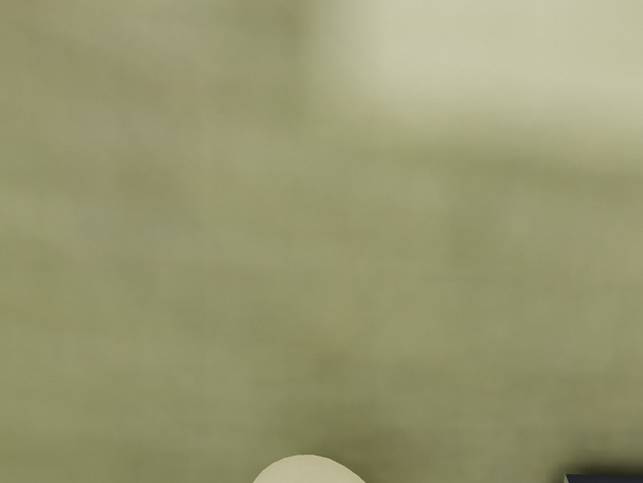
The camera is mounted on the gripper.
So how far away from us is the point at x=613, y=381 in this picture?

123 mm

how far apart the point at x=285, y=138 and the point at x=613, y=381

47 mm

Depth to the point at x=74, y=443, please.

130 mm

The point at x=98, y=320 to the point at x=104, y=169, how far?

18 mm

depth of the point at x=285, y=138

113 mm

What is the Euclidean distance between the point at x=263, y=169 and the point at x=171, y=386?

29 mm

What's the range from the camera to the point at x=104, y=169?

115 mm

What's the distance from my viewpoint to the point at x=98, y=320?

123 mm

